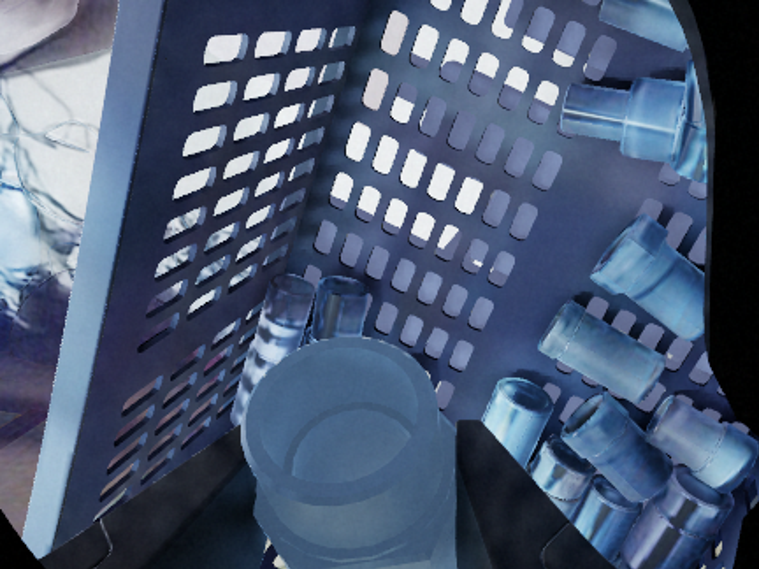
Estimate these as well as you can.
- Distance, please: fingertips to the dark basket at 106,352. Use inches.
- Close to 7.8 in.
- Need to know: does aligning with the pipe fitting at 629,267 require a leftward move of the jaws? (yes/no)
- No.
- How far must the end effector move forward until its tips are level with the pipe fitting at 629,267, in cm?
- Approximately 23.0 cm.
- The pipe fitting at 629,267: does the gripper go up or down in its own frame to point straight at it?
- The gripper should go down.
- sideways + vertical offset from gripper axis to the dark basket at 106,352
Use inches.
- Shift 4.4 in to the left and 2.4 in down.
